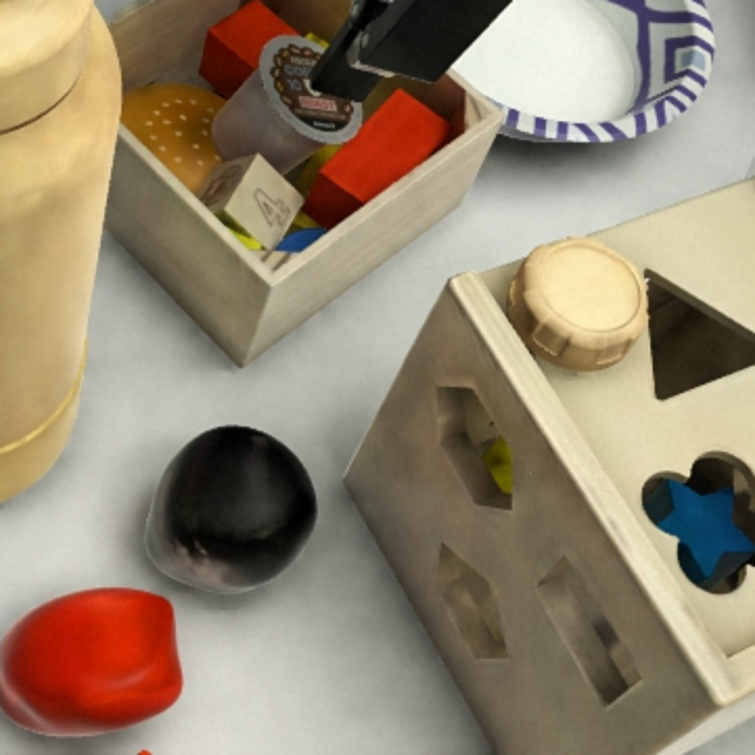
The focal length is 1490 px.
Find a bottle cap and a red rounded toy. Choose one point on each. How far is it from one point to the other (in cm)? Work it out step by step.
Bottle cap: pixel (586, 310), depth ≈ 43.7 cm
Red rounded toy: pixel (103, 684), depth ≈ 46.0 cm
Gap in the image plane ≈ 18.4 cm
Depth gap = 46.0 - 43.7 = 2.3 cm
Straight-line distance = √(gap in the image plane² + depth gap²) = √(18.4² + 2.3²) = 18.5 cm
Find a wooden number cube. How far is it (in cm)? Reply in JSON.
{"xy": [231, 185], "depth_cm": 58.1}
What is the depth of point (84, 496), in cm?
54.5
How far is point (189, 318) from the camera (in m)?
0.592
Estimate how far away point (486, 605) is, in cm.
53.3
